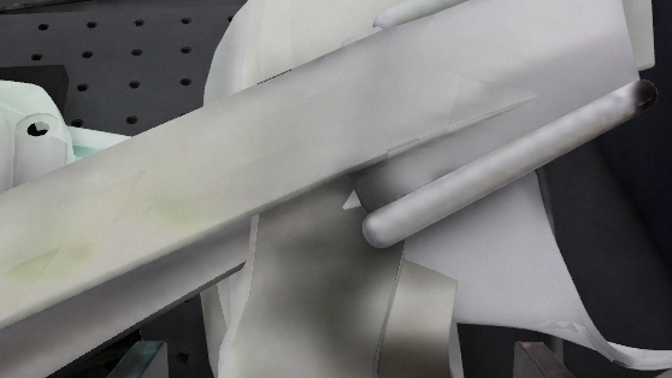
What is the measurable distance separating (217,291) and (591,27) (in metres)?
0.14

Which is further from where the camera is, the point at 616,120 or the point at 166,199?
the point at 616,120

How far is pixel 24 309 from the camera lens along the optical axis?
5.16 inches

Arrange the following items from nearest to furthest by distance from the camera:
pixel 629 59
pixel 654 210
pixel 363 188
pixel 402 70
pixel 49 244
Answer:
pixel 49 244 → pixel 363 188 → pixel 402 70 → pixel 629 59 → pixel 654 210

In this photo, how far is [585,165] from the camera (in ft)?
1.08

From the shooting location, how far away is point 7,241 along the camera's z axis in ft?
0.47

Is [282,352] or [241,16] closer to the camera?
[282,352]

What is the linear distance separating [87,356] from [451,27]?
0.454 feet

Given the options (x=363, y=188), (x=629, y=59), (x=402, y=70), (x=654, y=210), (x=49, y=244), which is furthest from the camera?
(x=654, y=210)

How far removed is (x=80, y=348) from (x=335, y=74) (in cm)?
9.6

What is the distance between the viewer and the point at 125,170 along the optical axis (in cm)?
15.5

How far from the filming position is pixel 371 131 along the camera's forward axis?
17.1 cm

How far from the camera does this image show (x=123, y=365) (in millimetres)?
144

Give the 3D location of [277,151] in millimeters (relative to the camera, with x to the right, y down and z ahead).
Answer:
(-14, -9, 162)

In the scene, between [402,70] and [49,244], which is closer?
[49,244]

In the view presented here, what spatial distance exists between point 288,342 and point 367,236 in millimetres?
34

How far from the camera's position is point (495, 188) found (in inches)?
6.89

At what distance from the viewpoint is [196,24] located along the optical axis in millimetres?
368

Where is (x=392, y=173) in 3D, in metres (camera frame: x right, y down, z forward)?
(0.014, -0.004, 0.170)

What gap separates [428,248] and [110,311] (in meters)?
0.08

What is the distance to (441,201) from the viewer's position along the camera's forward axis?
0.17 meters

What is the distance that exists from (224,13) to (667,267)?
0.856ft

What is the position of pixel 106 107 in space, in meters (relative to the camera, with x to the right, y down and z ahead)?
(-0.112, -0.039, 0.323)
